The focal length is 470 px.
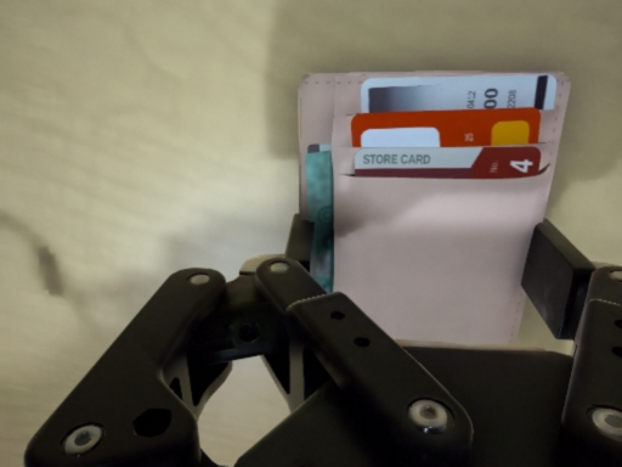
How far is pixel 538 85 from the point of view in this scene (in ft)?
0.432

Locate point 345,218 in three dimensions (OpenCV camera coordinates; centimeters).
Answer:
(1.1, -0.5, 14.4)

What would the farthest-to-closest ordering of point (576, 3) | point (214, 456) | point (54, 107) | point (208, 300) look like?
1. point (214, 456)
2. point (54, 107)
3. point (576, 3)
4. point (208, 300)

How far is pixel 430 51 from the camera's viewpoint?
15.0 cm

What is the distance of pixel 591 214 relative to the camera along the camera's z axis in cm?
16.9

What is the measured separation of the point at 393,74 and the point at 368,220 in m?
0.042

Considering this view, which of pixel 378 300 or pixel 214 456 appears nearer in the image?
pixel 378 300

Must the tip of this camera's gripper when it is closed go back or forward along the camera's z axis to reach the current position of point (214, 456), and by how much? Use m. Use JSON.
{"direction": "forward", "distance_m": 0.064}

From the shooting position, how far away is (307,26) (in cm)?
14.9

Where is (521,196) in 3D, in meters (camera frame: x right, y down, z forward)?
(0.061, -0.011, 0.138)

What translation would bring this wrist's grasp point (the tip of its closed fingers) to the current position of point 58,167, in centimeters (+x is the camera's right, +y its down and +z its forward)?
(-12.8, -2.5, 0.8)

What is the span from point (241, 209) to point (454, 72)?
3.42 inches

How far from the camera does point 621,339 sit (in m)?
0.082

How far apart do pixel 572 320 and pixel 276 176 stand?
4.04 inches

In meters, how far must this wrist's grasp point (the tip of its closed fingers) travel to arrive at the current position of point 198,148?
0.081

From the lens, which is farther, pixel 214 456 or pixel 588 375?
pixel 214 456

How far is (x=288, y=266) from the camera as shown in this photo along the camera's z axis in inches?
4.58

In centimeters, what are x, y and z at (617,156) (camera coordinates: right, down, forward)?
(10.3, -2.6, 16.0)

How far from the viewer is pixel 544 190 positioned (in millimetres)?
142

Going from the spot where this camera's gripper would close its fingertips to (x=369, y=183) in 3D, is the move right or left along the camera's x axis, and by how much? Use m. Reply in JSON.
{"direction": "left", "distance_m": 0.018}

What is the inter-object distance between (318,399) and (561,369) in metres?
0.045

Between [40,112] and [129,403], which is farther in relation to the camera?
[40,112]

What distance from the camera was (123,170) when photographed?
173mm

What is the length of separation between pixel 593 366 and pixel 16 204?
192mm

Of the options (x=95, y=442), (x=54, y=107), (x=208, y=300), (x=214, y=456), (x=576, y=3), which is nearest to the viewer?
(x=95, y=442)

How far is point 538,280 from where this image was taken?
14.1 cm
